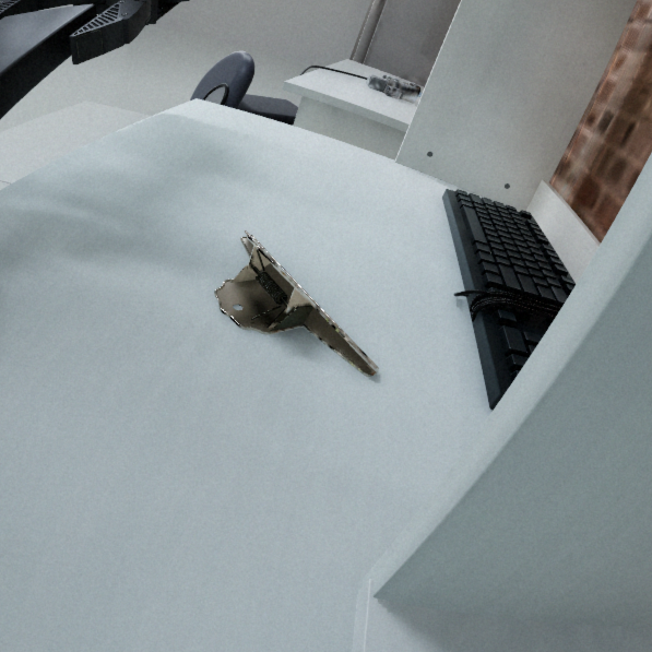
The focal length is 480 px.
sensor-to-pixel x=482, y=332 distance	380 mm
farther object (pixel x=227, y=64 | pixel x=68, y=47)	pixel x=227, y=64
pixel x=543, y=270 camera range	492 mm
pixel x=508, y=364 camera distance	340 mm
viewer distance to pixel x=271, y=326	322 mm
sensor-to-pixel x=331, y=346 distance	325 mm
